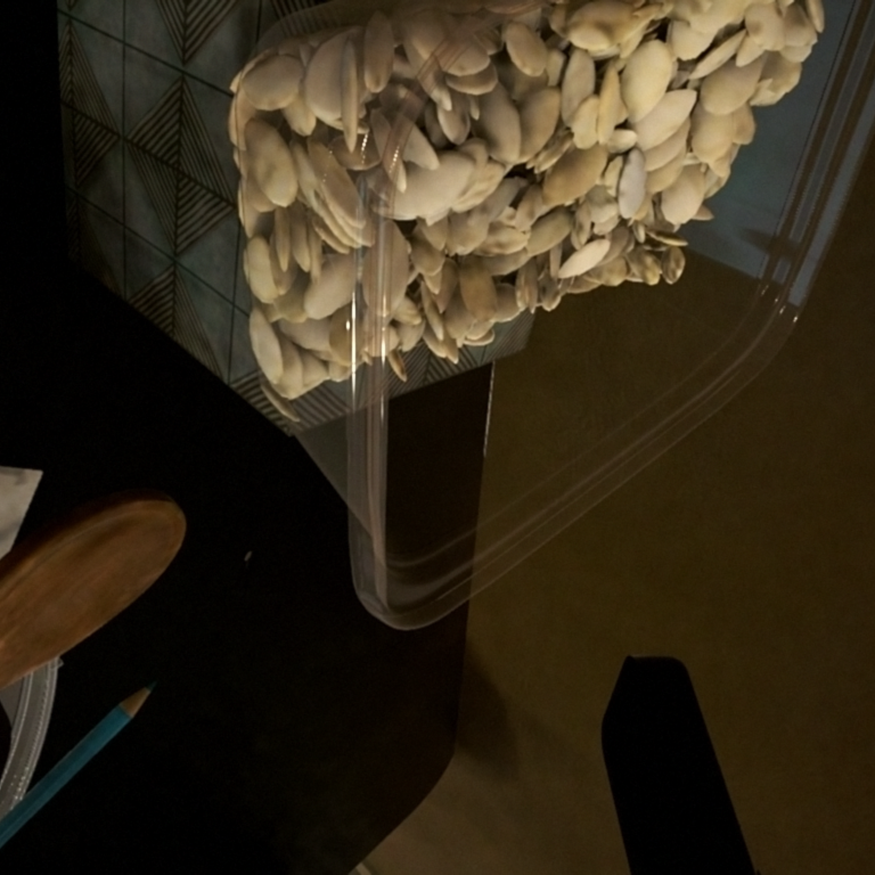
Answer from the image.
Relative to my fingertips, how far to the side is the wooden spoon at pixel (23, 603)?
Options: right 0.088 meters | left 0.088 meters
left 0.088 meters
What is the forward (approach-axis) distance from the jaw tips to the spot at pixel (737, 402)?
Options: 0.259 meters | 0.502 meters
0.259 meters
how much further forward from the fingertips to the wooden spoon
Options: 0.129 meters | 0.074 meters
0.074 meters
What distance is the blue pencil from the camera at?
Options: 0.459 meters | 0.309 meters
0.309 meters
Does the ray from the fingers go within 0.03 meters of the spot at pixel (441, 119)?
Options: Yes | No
No
